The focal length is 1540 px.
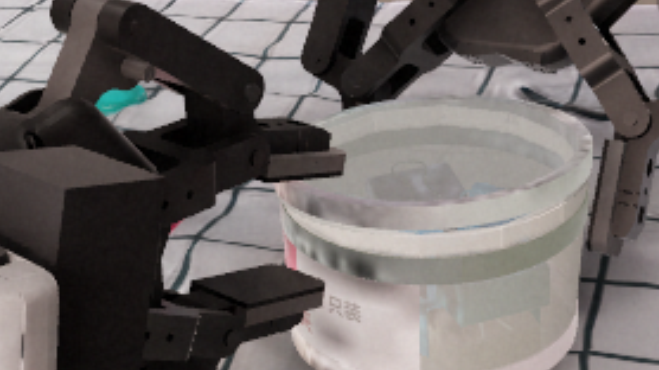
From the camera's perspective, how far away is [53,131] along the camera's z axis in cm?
35.0

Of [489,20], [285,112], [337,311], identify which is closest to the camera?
[337,311]

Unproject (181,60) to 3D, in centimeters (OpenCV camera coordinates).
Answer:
(-3.6, -3.1, 37.5)

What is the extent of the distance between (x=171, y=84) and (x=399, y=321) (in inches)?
4.49

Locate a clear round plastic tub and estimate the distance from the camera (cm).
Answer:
[501,330], 47.4 cm

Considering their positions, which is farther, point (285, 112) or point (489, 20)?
point (285, 112)

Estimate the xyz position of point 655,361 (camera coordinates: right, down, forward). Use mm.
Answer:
(103, 56, 497)

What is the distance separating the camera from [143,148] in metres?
0.396

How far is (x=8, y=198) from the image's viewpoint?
0.894ft

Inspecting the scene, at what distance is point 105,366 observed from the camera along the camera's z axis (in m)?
0.283

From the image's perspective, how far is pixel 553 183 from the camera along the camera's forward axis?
1.517ft

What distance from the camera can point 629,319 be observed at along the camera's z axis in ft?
1.707

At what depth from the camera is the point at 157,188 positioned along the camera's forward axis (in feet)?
0.924

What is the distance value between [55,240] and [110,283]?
17 mm

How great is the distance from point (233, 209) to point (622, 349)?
0.175 meters

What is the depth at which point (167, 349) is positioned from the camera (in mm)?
391

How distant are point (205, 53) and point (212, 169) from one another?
0.029 m
